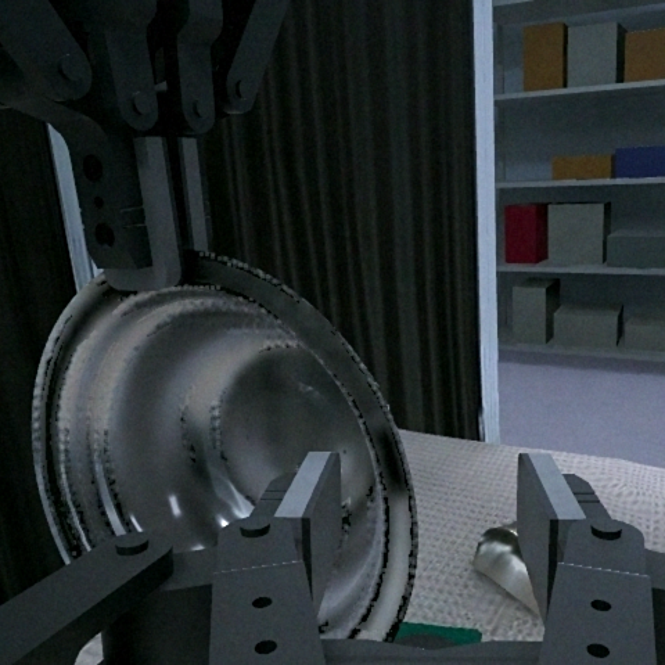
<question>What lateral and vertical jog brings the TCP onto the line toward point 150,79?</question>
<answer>left 6.6 cm; up 9.5 cm</answer>
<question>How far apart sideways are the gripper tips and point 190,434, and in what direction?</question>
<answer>left 8.5 cm</answer>
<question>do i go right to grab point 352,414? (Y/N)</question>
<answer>N</answer>
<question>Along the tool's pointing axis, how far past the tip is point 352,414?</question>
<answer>6.4 cm</answer>
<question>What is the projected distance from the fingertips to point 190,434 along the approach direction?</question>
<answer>8.4 cm</answer>
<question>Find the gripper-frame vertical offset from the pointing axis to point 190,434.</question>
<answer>down 1.3 cm</answer>
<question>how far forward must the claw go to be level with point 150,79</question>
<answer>2.1 cm</answer>
